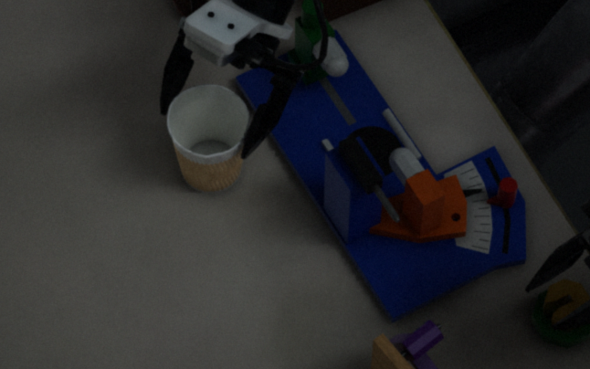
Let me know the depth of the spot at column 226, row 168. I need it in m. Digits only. 1.70
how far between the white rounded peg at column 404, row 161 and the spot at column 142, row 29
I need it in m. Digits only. 0.31
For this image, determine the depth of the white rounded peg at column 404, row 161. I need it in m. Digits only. 1.66
